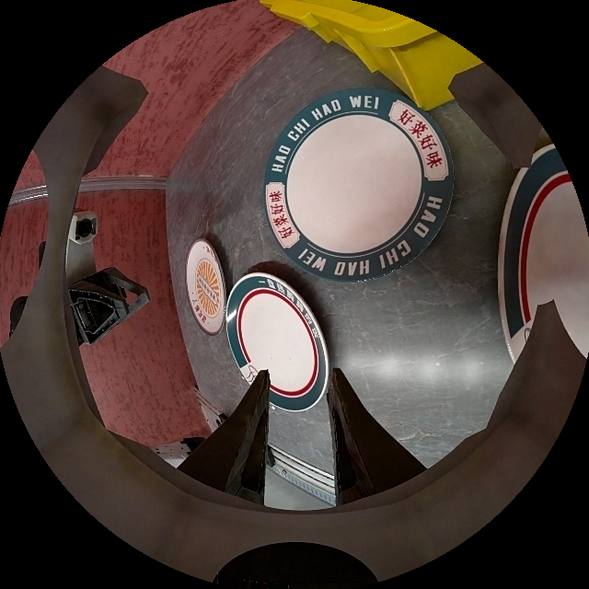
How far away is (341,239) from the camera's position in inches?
6.60

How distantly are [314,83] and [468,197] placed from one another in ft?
0.677

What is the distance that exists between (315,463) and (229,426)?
12.15 inches

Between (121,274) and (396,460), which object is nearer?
(396,460)

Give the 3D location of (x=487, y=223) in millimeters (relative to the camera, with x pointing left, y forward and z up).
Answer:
(-132, 92, 49)

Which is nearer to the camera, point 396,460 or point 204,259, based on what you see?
point 396,460

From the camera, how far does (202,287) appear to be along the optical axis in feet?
1.229

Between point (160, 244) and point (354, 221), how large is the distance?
0.648 meters

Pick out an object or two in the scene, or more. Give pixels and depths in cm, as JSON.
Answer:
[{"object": "white plate", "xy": [269, 341], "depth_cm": 25.8}]

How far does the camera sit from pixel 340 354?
0.642 feet

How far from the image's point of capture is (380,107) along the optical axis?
4.27 inches

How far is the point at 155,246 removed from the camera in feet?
1.814

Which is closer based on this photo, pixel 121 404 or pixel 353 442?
pixel 353 442

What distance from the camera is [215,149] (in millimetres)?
291

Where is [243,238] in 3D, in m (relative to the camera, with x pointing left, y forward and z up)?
(0.069, 0.268, 0.076)

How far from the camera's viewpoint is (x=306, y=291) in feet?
0.691

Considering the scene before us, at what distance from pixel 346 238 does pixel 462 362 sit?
140mm

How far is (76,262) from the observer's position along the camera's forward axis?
5.29 inches
